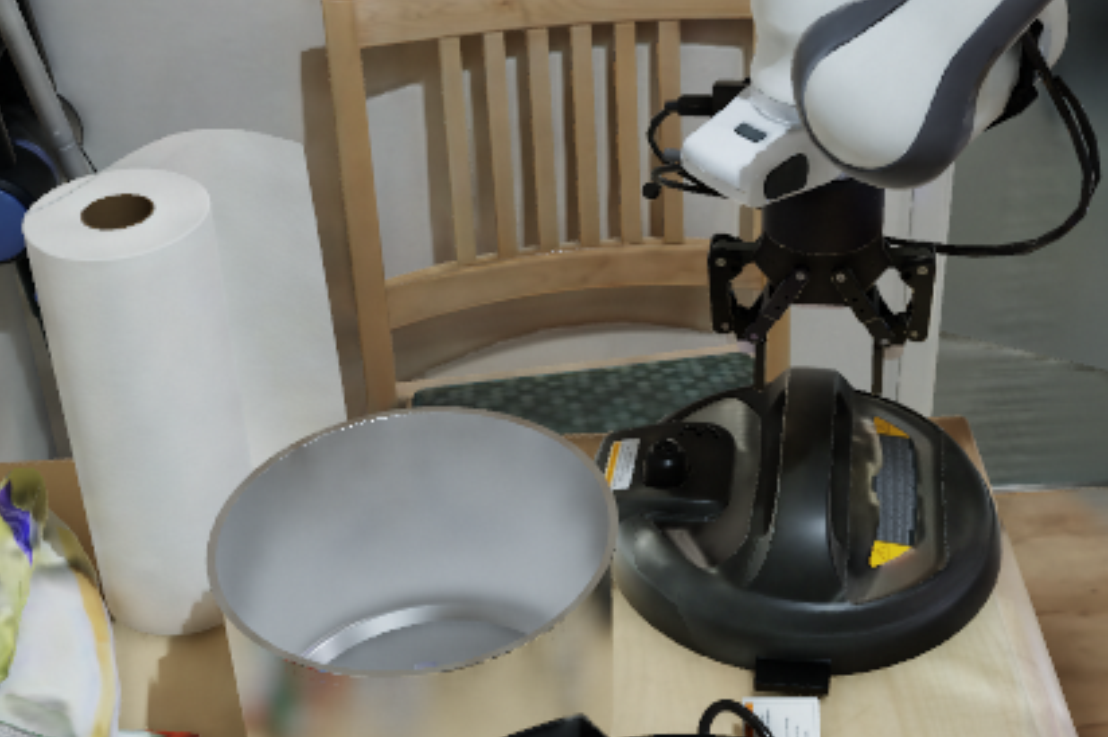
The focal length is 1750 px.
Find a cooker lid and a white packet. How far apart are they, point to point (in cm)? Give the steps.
Cooker lid: pixel (805, 482), depth ≈ 110.7 cm
White packet: pixel (76, 679), depth ≈ 103.5 cm
Difference in the image plane ≈ 44.6 cm
Depth difference = 110.7 - 103.5 = 7.2 cm
Total distance = sqrt(difference in the image plane^2 + depth difference^2) = sqrt(44.6^2 + 7.2^2) = 45.2 cm
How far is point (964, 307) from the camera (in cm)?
270.6
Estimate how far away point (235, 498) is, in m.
0.973
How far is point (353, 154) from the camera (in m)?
1.754
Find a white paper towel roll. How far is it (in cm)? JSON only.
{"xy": [146, 270], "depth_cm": 97.5}
